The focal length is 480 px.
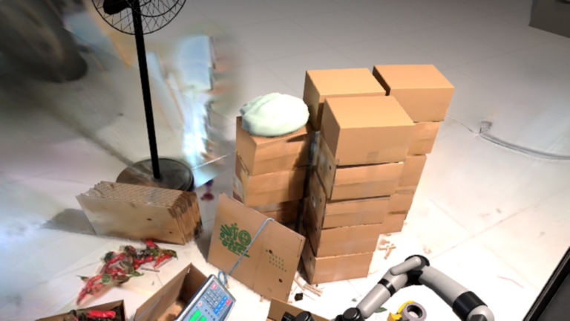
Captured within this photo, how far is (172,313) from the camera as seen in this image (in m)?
2.107

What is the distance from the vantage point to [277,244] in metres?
2.130

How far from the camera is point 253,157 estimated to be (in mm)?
2022

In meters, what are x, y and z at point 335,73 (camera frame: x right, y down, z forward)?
(0.226, -0.385, 2.133)

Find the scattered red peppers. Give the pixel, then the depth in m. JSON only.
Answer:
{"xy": [158, 253], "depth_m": 2.378}

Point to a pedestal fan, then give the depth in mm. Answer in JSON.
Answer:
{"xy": [166, 175], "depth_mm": 2850}

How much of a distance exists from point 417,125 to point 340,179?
20.72 inches

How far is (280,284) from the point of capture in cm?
217.8

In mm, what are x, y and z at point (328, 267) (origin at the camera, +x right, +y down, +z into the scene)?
(207, 507, 2283)

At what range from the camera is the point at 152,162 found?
107.15 inches

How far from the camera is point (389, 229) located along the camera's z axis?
8.666 feet

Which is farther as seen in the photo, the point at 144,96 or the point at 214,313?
the point at 144,96

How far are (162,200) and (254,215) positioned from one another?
43.6 centimetres

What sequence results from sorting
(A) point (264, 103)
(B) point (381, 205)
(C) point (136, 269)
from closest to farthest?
(A) point (264, 103), (B) point (381, 205), (C) point (136, 269)

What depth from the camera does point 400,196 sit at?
97.51 inches

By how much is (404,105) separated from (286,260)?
86.3 centimetres

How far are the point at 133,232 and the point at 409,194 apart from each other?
1.417 metres

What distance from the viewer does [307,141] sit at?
2.088 metres

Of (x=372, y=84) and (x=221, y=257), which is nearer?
(x=372, y=84)
